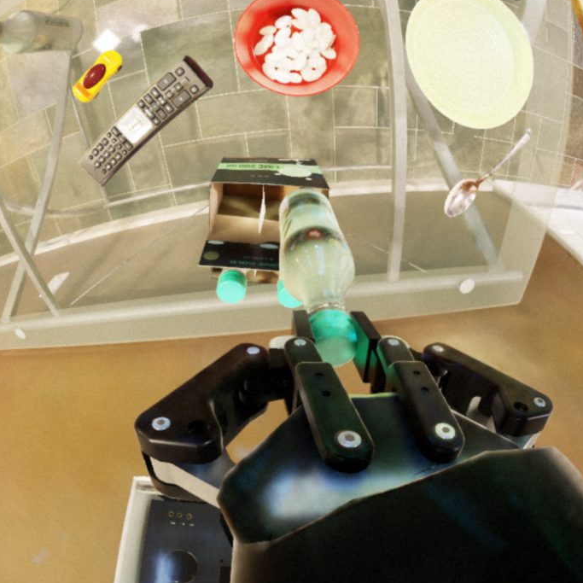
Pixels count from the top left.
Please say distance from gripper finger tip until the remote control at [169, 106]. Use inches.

~11.4 inches.

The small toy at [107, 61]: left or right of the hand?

Left.

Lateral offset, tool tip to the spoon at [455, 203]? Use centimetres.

22.7 centimetres to the right.

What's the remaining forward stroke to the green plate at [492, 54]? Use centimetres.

~17.6 centimetres.

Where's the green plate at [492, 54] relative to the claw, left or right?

Right.

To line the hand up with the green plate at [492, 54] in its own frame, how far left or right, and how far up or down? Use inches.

9.6 inches to the right, 11.0 inches up.

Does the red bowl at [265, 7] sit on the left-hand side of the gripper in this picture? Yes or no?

Yes.

